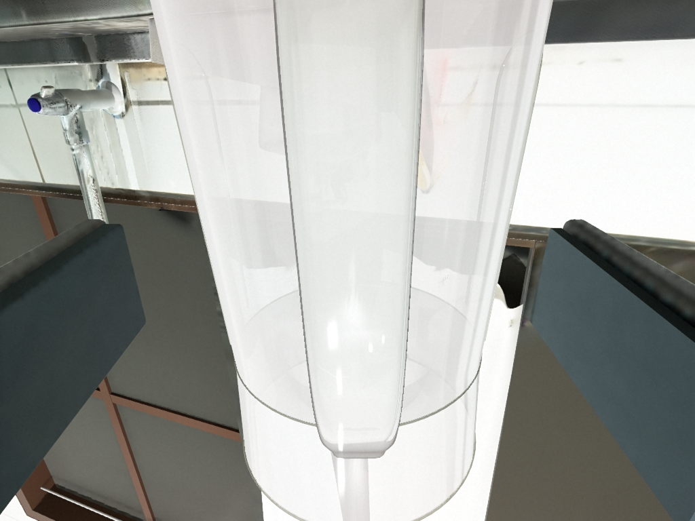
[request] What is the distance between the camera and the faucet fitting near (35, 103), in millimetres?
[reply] Roughly 437 millimetres.
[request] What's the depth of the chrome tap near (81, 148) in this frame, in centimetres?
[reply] The chrome tap near (81, 148) sits about 49.2 centimetres away.
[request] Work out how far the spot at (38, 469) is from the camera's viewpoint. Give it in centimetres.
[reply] Looks like 127.4 centimetres.
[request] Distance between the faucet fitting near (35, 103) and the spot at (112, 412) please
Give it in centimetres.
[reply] 82.1 centimetres or so.
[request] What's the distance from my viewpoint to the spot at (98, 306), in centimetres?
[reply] Somewhere near 6.7 centimetres.
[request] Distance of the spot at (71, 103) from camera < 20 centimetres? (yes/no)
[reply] no
